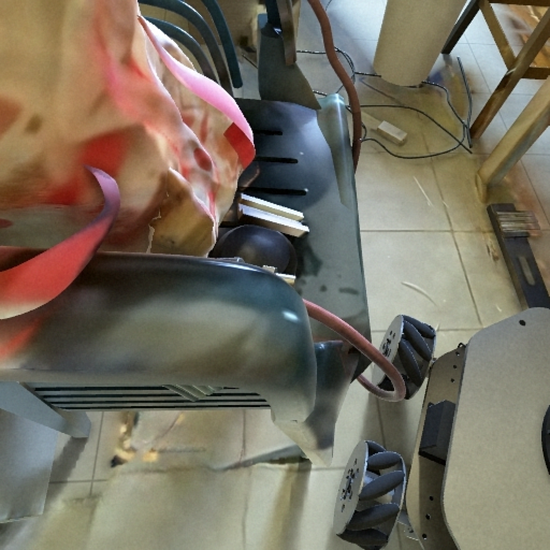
> For my depth test, please say which of the pink hose at 399,384 and the dark slotted block at 515,229 is the farther object. Answer in a sentence.
Checking the pink hose at 399,384 against the dark slotted block at 515,229, the farther from the camera turns out to be the dark slotted block.
> For my depth test, please say which of the white channel offcut at 250,205 and the spot at pixel 20,77 is the farther object. Answer in a sentence.
Checking the white channel offcut at 250,205 against the spot at pixel 20,77, the farther from the camera turns out to be the white channel offcut at 250,205.
> For my depth test, please say which of the spot at pixel 366,529 and the spot at pixel 87,217 is the farther object. Answer in a sentence.
Checking the spot at pixel 366,529 against the spot at pixel 87,217, the farther from the camera turns out to be the spot at pixel 366,529.
> For my depth test, please say which of the spot at pixel 283,200 and the spot at pixel 482,4 is the farther object. Answer in a sentence.
Checking the spot at pixel 283,200 against the spot at pixel 482,4, the farther from the camera turns out to be the spot at pixel 482,4.
> For my depth test, please say which of the spot at pixel 498,459 and the spot at pixel 11,142 is the farther object. Answer in a sentence.
Checking the spot at pixel 498,459 against the spot at pixel 11,142, the farther from the camera turns out to be the spot at pixel 498,459.
> Compute the norm of the vector from the white channel offcut at 250,205 to the pink hose at 399,384. [centimeters] A rough figure will do. Answer in a sentence.
The distance of the white channel offcut at 250,205 from the pink hose at 399,384 is about 26 centimeters.
